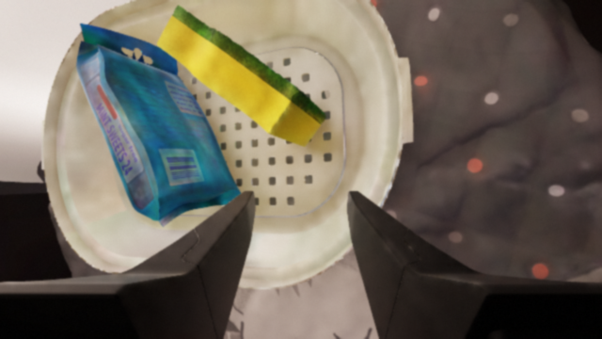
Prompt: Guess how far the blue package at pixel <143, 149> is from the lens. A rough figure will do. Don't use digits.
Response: sixteen centimetres

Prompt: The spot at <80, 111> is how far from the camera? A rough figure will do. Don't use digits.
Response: twenty-five centimetres

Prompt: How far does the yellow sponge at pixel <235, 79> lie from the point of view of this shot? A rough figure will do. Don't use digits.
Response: fourteen centimetres

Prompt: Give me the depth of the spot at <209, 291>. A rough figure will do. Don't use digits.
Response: seven centimetres

